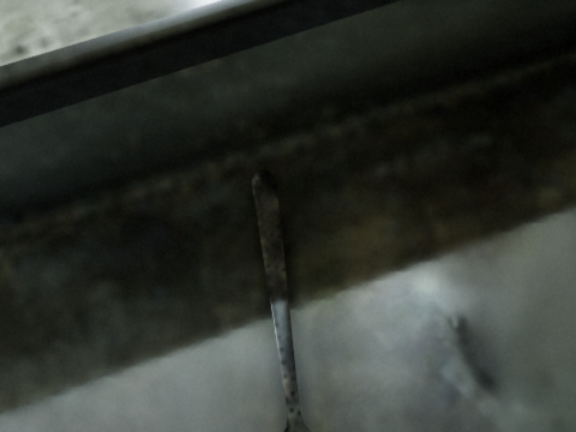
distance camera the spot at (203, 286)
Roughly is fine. 28 cm
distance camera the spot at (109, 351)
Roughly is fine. 27 cm
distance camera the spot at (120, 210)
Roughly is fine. 28 cm
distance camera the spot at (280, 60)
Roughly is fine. 18 cm
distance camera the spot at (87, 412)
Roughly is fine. 27 cm
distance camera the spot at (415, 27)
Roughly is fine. 19 cm
